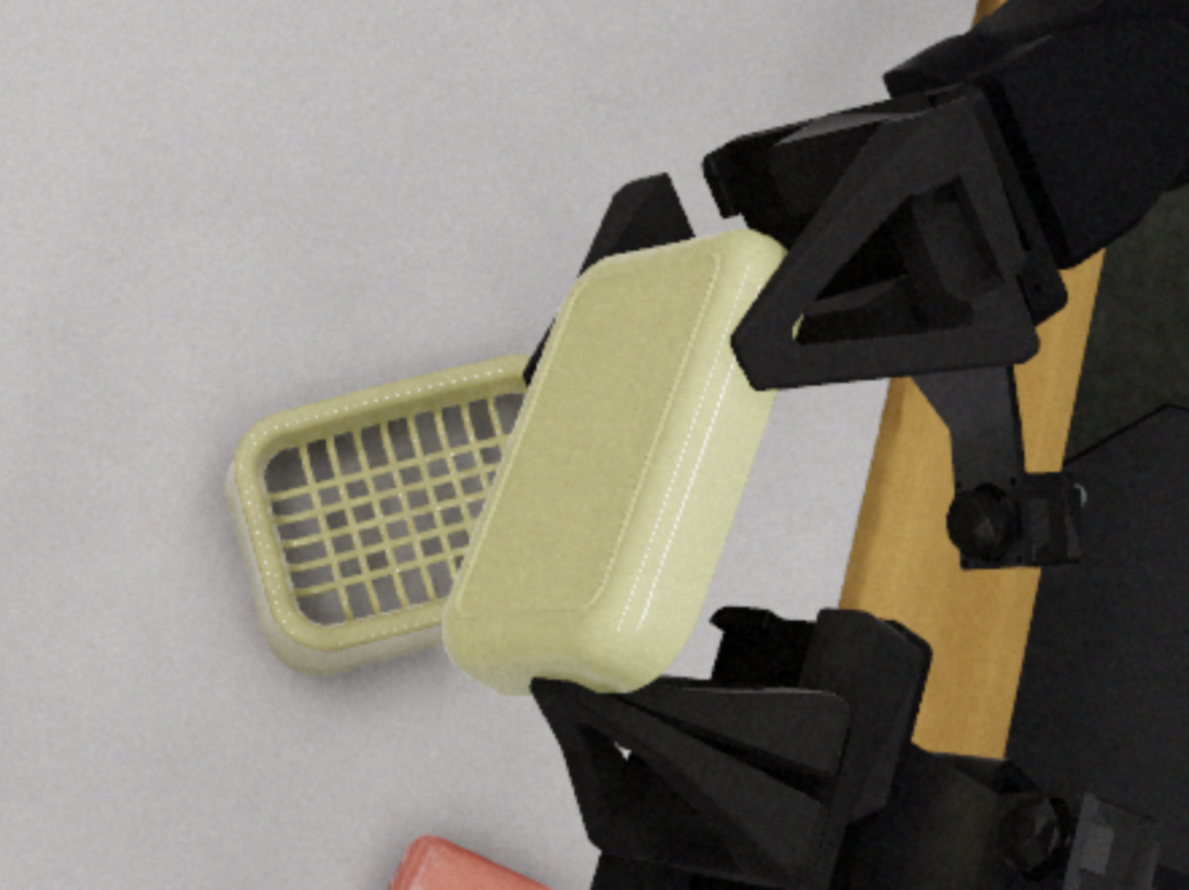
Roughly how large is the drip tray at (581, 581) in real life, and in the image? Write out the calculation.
Actual span: about 11.8 cm
Edges: (547, 676), (717, 232)
Span in the image = sqrt((717 - 547)^2 + (676 - 232)^2) = 475 px
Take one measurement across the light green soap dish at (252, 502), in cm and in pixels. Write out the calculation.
Actual span: about 9.2 cm
Edges: (367, 388), (436, 646)
Span in the image = sqrt((436 - 367)^2 + (646 - 388)^2) = 267 px
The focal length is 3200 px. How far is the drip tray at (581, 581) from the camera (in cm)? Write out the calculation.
Depth = focal length * actual span / span in the image = 3200 * 11.8 / 475 = 79.5 cm
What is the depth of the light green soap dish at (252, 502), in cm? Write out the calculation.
Depth = focal length * actual span / span in the image = 3200 * 9.2 / 267 = 110.3 cm
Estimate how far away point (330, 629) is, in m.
1.080
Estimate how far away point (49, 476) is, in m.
1.123
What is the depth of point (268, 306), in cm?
115.5
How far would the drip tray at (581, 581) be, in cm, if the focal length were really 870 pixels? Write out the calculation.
Depth = focal length * actual span / span in the image = 870 * 11.8 / 475 = 21.6 cm
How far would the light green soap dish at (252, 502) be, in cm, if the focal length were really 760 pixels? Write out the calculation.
Depth = focal length * actual span / span in the image = 760 * 9.2 / 267 = 26.2 cm
